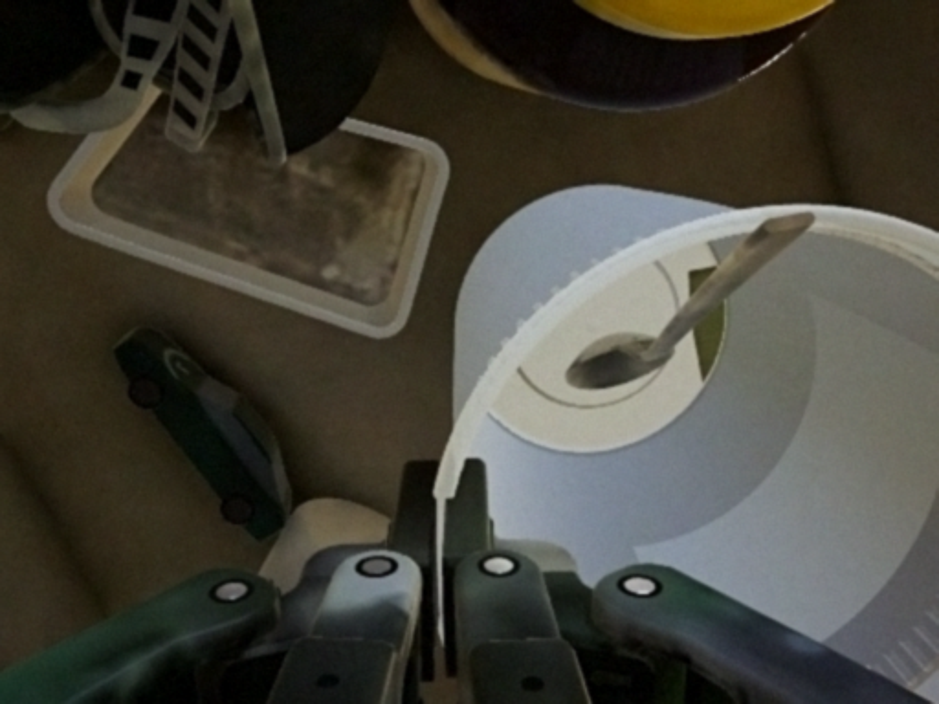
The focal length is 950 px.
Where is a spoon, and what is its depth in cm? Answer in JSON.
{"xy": [747, 259], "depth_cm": 14.7}
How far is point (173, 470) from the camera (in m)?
0.299
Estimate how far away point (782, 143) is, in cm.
28.1
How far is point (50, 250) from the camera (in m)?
0.275
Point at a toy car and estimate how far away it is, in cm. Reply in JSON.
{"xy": [156, 360], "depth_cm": 26.4}
